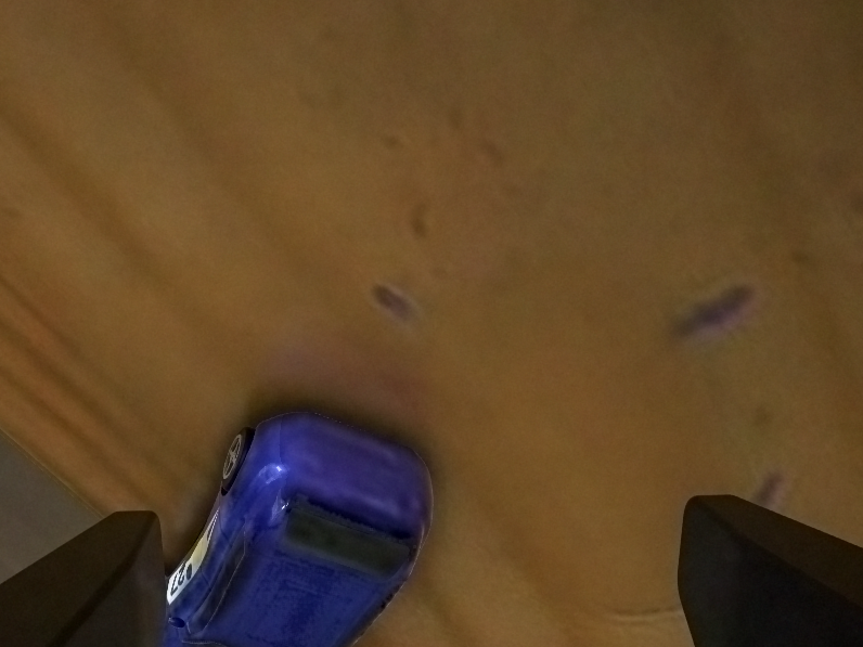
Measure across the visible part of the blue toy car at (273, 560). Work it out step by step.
True span ≈ 3.3 cm
Edge pixels: (202, 525), (380, 613)
Span in pixels = √((380 - 202)² + (613 - 525)²) = 199 px
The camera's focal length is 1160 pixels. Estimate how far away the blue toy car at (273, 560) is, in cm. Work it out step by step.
Distance from the camera = focal length × true span / span in pixels = 1160 × 3.3 / 199 = 19.2 cm
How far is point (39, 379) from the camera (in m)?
0.180
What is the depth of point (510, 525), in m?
0.200
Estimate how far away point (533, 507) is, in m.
0.196
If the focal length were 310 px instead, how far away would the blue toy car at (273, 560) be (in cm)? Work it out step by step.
Distance from the camera = focal length × true span / span in pixels = 310 × 3.3 / 199 = 5.1 cm
